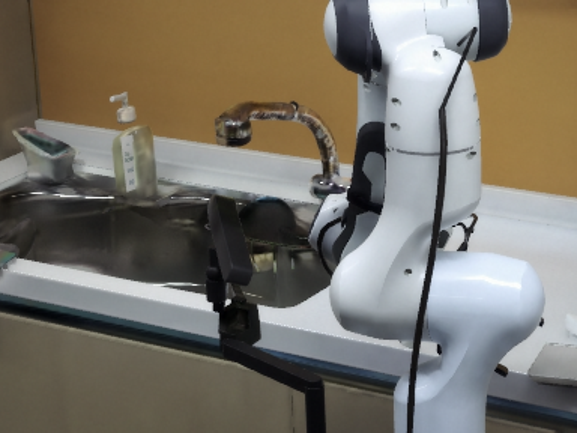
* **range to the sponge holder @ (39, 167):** 3.99 m.
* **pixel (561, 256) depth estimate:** 3.43 m.
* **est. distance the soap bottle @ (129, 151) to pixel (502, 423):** 1.08 m.
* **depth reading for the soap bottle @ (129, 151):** 3.83 m.
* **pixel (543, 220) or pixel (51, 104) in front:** Pixel (543, 220).
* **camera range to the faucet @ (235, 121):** 3.45 m.
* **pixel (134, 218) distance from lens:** 3.90 m.
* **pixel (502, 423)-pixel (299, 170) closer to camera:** Pixel (502, 423).
